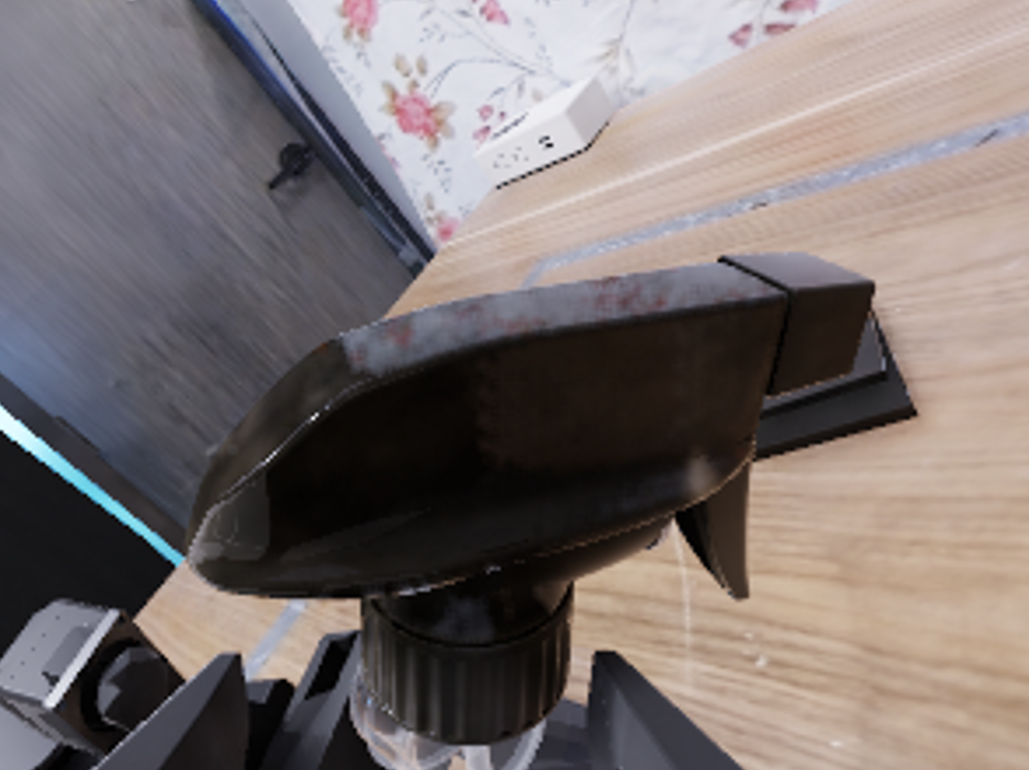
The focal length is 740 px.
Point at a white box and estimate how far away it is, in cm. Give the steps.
Pixel: (519, 152)
Edges: (483, 169), (610, 101)
Size in the image = sqrt((610 - 483)^2 + (169 - 101)^2) = 144 px
Actual size ≈ 15.1 cm
Distance from the camera = focal length * actual size / size in the image = 740 * 15.1 / 144 = 77.6 cm
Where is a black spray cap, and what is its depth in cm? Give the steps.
Pixel: (505, 428)
Edges: (320, 601), (860, 274)
Size in the image = sqrt((860 - 320)^2 + (601 - 274)^2) = 631 px
Actual size ≈ 7.9 cm
Distance from the camera = focal length * actual size / size in the image = 740 * 7.9 / 631 = 9.3 cm
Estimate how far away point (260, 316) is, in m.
1.975
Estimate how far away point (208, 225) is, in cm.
190.6
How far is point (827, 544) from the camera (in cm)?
25.2
